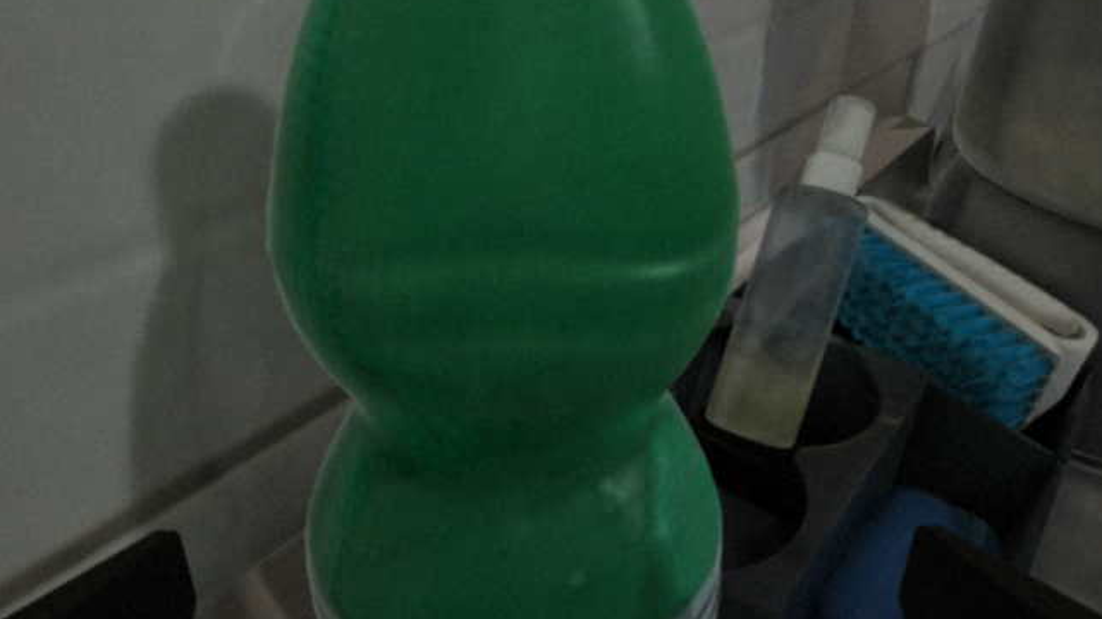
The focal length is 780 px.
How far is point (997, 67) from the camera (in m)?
0.378
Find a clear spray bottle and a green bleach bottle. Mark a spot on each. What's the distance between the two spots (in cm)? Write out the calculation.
Clear spray bottle: pixel (803, 301), depth ≈ 32.3 cm
Green bleach bottle: pixel (532, 64), depth ≈ 9.5 cm
Offset across the image ≈ 11.2 cm
Depth offset = 32.3 - 9.5 = 22.8 cm
Distance = √(offset across the image² + depth offset²) = √(11.2² + 22.8²) = 25.4 cm
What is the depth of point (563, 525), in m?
0.129
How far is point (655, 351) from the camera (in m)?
0.112
